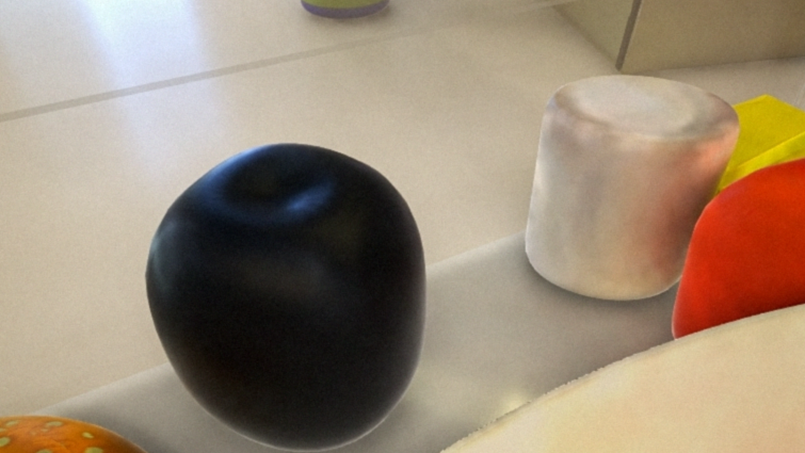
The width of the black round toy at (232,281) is 0.050 m.
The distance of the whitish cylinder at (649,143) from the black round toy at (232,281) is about 0.094 m.
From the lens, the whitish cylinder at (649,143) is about 0.133 m away.
